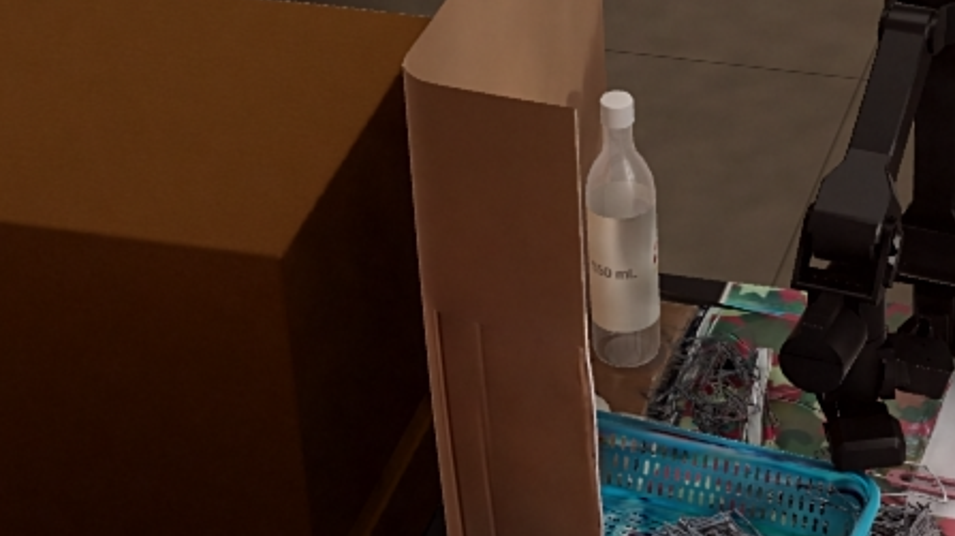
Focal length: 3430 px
The span of the translucent bottle at [616, 323] from edge to edge is 0.06 meters.
